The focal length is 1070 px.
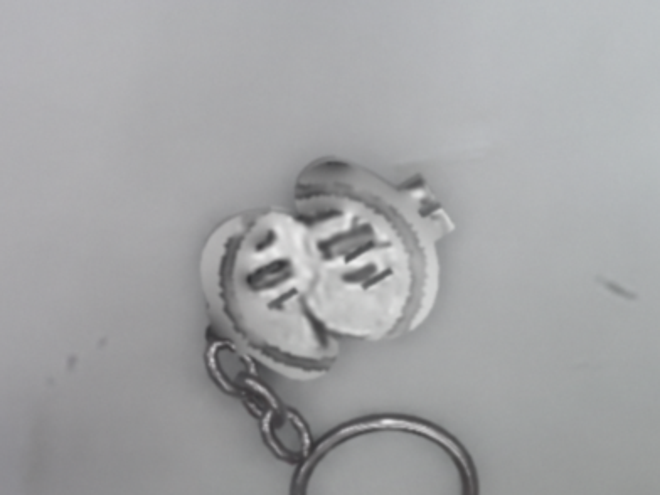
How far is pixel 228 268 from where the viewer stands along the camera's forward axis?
0.503 feet

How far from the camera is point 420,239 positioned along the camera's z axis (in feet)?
0.502

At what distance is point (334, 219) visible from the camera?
0.151 metres

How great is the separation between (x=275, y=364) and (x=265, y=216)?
24mm

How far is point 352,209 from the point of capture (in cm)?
15.1

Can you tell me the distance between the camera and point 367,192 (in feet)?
0.492

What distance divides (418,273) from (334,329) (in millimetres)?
15

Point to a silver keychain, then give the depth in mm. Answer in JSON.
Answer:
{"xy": [352, 219], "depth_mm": 151}

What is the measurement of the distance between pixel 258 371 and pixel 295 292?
0.014 m

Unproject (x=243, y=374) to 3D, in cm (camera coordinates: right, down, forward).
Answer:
(-1.3, 1.9, 15.9)

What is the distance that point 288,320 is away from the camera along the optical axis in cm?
15.7

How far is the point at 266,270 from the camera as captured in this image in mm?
155

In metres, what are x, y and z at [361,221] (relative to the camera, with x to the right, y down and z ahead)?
(0.004, -0.004, 0.151)

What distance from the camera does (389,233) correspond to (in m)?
0.152
